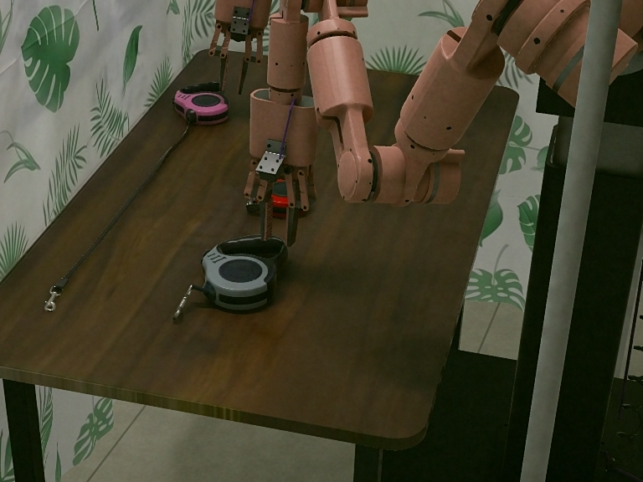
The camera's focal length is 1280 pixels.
### what is distance between the pink retractable leash housing near 215,105 and pixel 555,350
1.15 m.

### What is the depth value of the pink retractable leash housing near 215,105?
2.11 m.

### Along the viewing direction, how far away is pixel 313,281?
1.72 m.

### what depth is the grey retractable leash housing near 254,275 at
1.66 m.

### Work out how far pixel 408,394 is from the camera's viewpoint.
1.52 m.

### What's the z-distance of pixel 450,53 from the camera?
1.31 m.

### If I'm looking through this camera, how far away is pixel 318,432?
1.47 m.

### I want to know how far pixel 555,350 is from the camera.
1.07 m.

